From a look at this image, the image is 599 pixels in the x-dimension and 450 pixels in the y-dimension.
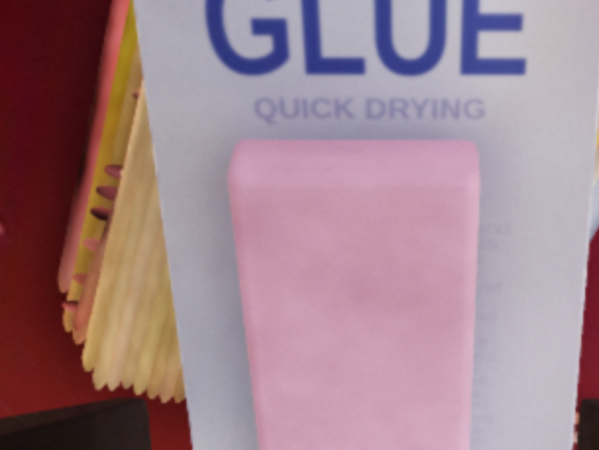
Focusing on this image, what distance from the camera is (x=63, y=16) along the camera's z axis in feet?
0.478

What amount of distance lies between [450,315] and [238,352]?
2.6cm

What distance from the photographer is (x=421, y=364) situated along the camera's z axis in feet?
0.392

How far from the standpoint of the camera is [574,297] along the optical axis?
0.396ft

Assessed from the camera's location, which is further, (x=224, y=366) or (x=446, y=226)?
(x=224, y=366)

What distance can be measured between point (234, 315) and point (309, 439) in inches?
0.63

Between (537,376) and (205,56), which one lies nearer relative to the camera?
(205,56)

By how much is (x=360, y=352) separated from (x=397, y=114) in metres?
0.026

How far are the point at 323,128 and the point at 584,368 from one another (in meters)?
0.080

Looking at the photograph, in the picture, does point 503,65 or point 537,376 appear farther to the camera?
point 537,376

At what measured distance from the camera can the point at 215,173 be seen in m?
0.115

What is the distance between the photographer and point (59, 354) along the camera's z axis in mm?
180

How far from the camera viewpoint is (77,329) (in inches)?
6.61

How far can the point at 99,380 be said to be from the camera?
164mm

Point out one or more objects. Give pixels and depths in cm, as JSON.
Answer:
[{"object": "pink rectangular block", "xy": [348, 447], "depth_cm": 12.8}]

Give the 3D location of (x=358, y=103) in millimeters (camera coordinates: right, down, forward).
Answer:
(6, -11, 109)

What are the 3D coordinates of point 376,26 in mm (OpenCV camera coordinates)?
(7, -18, 104)

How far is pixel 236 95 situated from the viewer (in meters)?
0.110
